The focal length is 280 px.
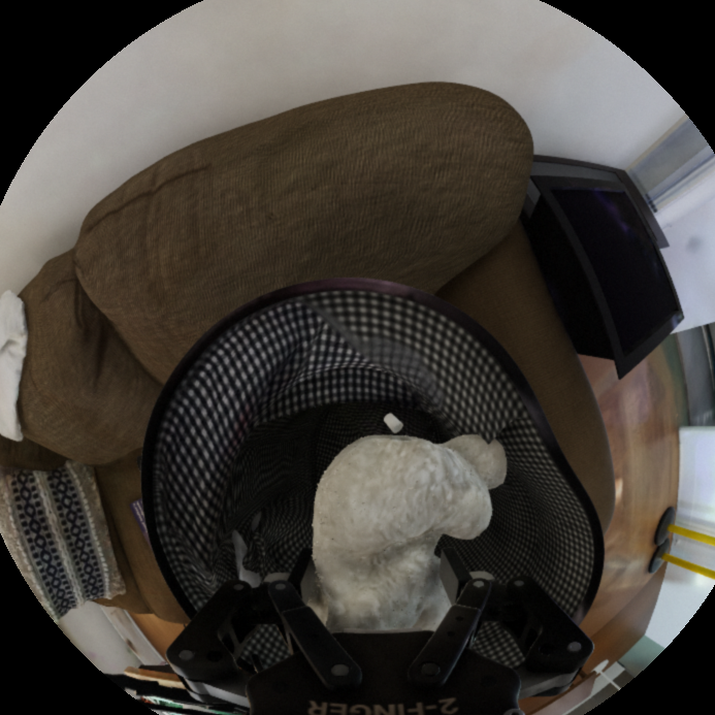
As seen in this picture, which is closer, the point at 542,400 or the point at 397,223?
the point at 397,223

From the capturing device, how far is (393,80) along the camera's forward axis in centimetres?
34.0

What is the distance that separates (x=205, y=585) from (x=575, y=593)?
31.8cm

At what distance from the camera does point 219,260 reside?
0.269 meters

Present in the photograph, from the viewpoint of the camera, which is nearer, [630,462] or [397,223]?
[397,223]

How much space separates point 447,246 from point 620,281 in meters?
0.326

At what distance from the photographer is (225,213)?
0.822 feet

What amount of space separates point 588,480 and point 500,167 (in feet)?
1.543

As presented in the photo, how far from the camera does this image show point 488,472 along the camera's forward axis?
0.157 metres

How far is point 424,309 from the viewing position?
0.174m

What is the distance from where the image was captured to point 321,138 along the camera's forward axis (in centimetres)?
23.8

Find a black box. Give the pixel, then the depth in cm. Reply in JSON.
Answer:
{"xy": [589, 339], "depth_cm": 36.3}

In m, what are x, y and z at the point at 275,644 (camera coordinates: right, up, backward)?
(-0.074, -0.238, -0.138)

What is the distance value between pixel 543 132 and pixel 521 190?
571 mm

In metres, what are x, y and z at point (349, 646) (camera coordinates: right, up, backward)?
(-0.005, -0.097, -0.058)

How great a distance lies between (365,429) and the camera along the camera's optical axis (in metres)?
0.555

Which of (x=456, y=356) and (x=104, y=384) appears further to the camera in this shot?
(x=104, y=384)

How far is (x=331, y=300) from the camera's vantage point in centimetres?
18.8
